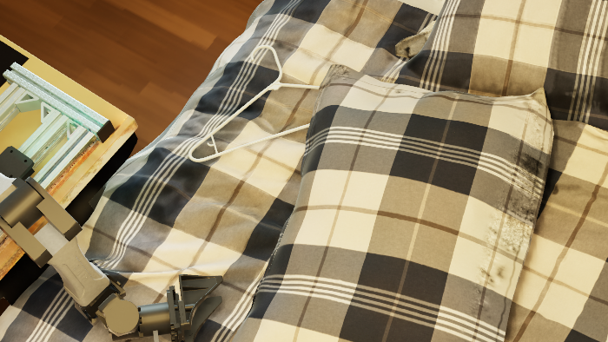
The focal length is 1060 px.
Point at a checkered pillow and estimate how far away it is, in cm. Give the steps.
Position in the image: (333, 317)
Edges: (288, 218), (515, 288)
Apparent size = √((515 - 288)² + (288 - 218)²) = 238 px
True size ≈ 43.6 cm
Distance = focal length × true size / apparent size = 1060 × 43.6 / 238 = 194.2 cm
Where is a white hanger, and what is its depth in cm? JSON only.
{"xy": [275, 87], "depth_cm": 225.0}
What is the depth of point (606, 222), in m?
2.01
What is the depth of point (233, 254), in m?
2.08
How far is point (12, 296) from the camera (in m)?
2.09
